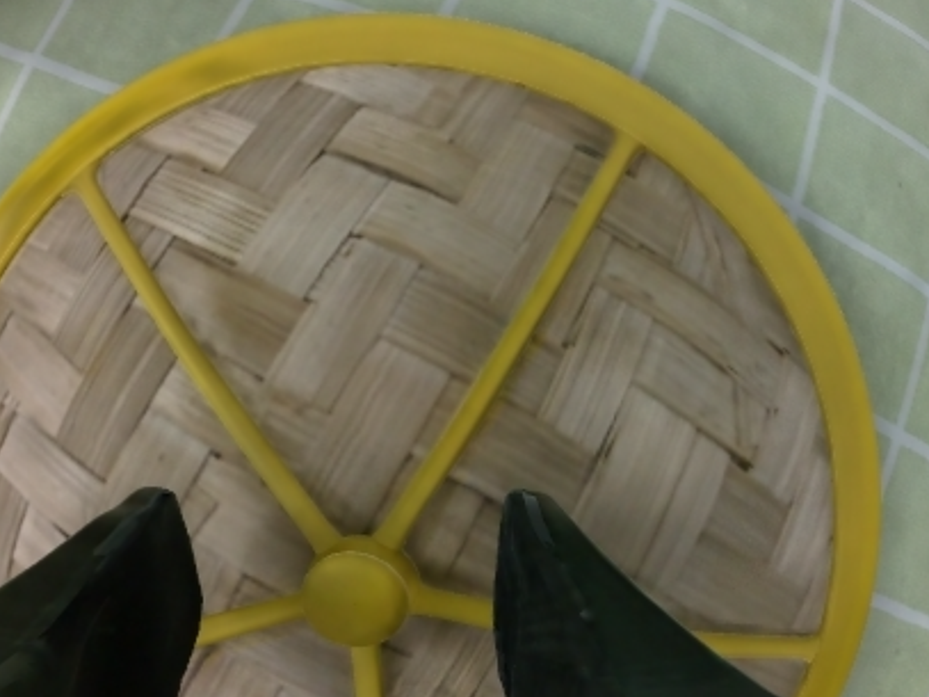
To be in line with pixel (345, 478), the fingertips should slide 0.2 cm left.
Per the wrist feed, pointing the jaws at pixel (656, 10) needs a move up.
The forward distance from the fingertips along the gripper's pointing direction to pixel (656, 10) is 10.0 cm.
The along-axis distance from the fingertips to pixel (345, 478) works out to 1.8 cm.
For the fingers to line up with pixel (656, 10), the hand should shift 6.9 cm right.
